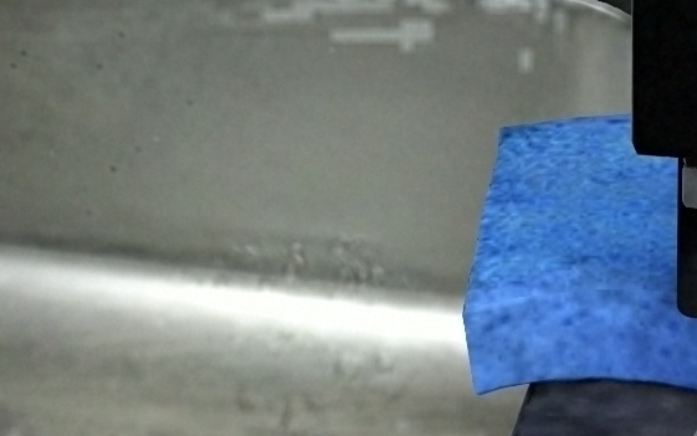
far object the spot at (661, 132) vs the spot at (189, 5): The spot at (189, 5)
far object the spot at (626, 333) vs the spot at (425, 188): The spot at (425, 188)
estimated 3D distance, the spot at (661, 132) to the spot at (626, 333): 89mm
